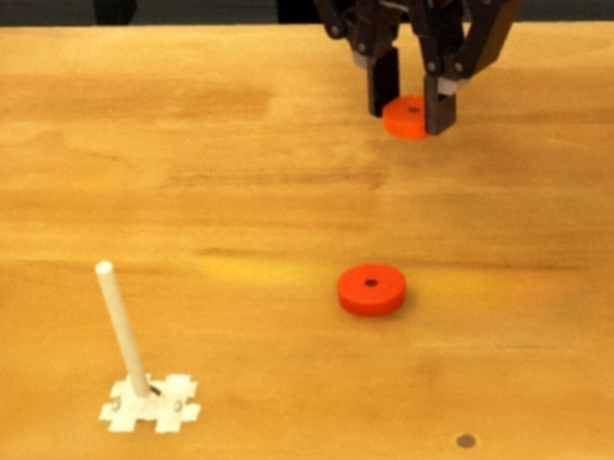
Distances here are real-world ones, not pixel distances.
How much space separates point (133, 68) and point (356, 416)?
0.405 m

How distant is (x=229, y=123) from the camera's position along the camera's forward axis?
978 mm

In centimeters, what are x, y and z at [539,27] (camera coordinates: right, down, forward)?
(16.3, -14.2, 106.4)

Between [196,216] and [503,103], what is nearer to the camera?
[196,216]

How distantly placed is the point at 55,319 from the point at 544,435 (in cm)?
26.7

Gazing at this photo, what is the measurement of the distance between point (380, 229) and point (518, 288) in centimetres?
9.6

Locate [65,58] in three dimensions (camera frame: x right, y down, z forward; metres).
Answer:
(-0.167, -0.119, 1.072)

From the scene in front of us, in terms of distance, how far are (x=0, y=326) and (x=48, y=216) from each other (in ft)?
0.347

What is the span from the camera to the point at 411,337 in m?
0.777

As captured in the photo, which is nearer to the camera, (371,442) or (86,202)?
(371,442)

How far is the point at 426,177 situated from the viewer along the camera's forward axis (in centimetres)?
90.7

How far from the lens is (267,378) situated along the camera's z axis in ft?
2.489

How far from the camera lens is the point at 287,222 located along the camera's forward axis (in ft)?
2.875

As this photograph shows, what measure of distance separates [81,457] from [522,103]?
0.397 m

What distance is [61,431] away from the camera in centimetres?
73.7

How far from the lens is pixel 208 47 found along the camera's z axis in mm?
1072

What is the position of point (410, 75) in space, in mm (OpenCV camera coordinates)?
(68, -103, 1017)

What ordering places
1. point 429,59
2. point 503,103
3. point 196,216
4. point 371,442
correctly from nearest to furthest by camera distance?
point 371,442
point 429,59
point 196,216
point 503,103

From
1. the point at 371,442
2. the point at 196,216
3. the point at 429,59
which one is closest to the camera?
the point at 371,442

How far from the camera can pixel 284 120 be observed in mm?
976

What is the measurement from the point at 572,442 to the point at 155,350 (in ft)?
0.714

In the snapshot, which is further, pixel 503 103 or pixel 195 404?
pixel 503 103

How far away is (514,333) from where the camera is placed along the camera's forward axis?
77.4cm
